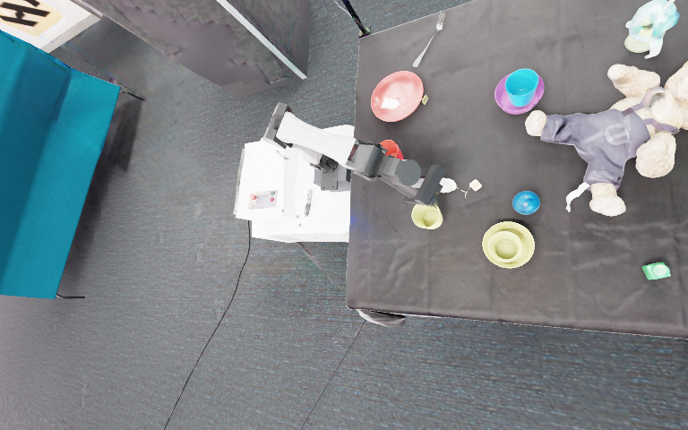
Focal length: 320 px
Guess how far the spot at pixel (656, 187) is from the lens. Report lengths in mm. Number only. 737
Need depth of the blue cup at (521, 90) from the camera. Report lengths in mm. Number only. 905
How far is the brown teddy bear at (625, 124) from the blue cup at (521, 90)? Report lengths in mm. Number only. 273
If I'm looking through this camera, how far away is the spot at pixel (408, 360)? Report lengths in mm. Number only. 1473
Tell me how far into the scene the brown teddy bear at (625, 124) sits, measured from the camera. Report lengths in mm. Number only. 714
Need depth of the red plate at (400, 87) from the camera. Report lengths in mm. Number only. 1097
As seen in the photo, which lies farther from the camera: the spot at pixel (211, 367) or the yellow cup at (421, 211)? spot at pixel (211, 367)
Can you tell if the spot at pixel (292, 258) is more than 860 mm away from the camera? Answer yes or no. yes
